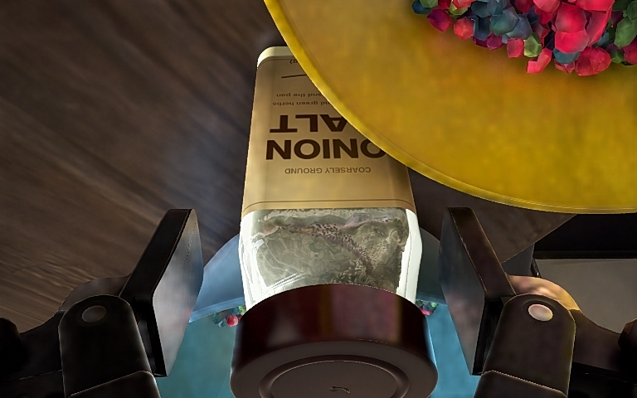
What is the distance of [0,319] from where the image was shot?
0.292ft

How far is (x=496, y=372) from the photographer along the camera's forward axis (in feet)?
0.239

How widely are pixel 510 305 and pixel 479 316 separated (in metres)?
0.010

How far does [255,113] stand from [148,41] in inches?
1.98

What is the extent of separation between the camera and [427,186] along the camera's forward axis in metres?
0.219

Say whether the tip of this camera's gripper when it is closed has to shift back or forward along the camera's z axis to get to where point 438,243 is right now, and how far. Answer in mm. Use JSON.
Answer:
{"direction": "forward", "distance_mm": 75}

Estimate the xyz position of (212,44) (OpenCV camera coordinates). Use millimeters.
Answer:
(-34, -50, 168)

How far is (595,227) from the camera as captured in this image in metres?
1.868

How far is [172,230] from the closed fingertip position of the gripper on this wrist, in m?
0.040

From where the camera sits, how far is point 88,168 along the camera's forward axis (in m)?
0.207

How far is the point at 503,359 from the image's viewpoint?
8.0cm

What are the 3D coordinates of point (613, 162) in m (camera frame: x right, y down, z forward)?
(0.076, -0.009, 0.134)

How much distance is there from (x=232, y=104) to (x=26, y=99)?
0.072m

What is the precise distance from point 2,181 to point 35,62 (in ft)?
0.212

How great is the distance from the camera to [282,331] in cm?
9.8

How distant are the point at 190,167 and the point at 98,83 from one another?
4.7 centimetres

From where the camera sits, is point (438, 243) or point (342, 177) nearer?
point (342, 177)

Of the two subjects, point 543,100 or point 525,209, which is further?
point 525,209

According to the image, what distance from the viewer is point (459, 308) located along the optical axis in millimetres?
116

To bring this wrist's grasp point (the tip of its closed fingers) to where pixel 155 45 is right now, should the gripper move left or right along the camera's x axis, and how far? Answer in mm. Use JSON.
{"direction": "left", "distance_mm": 53}

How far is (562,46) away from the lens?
12.9 cm

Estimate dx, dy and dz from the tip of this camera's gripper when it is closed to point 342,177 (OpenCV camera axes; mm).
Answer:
(6, -14, -16)

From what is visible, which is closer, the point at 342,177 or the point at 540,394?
the point at 540,394

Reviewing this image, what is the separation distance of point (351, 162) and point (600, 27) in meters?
0.069

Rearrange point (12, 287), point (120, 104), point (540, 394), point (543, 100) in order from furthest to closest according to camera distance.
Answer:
point (12, 287)
point (120, 104)
point (543, 100)
point (540, 394)

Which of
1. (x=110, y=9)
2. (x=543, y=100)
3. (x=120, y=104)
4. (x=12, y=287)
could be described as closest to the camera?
(x=543, y=100)

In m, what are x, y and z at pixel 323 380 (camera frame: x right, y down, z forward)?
(0.001, 0.037, 0.107)
